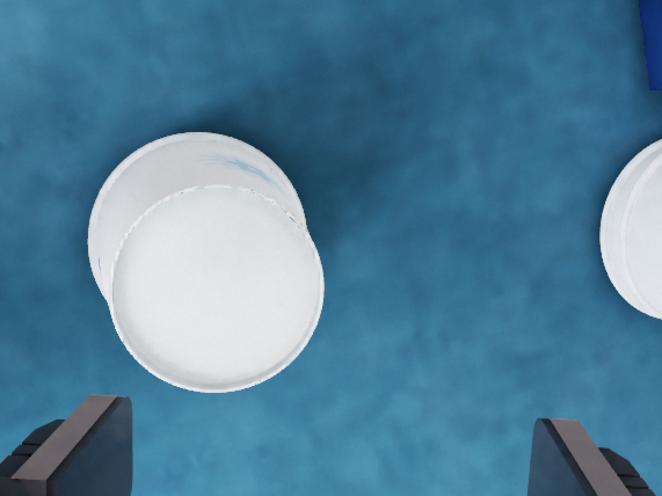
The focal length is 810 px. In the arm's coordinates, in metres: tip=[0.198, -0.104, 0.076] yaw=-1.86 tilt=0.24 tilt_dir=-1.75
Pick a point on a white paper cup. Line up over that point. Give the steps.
White paper cup: at (186, 279)
Going straight down, the gripper lands at: (281, 358)
Gap right in the picture ≈ -0.025 m
Gap up in the picture ≈ 0.021 m
Picture right, in the arm's axes = (cos(yaw), sin(yaw)) = (cos(-1.86), sin(-1.86)) = (-0.285, -0.958)
Picture up, in the arm's axes = (-sin(yaw), cos(yaw)) = (0.958, -0.285)
Move = gap right · picture right + gap up · picture up = -0.025 · (-0.285, -0.958) + 0.021 · (0.958, -0.285) = (0.027, 0.018) m
Goal = tip + move = (0.198, -0.104) + (0.027, 0.018) = (0.225, -0.086) m
Distance to move = √(0.027² + 0.018²) = 0.032 m
Lined up already (within 0.02 m)? 0.032 ≥ 0.02, so no
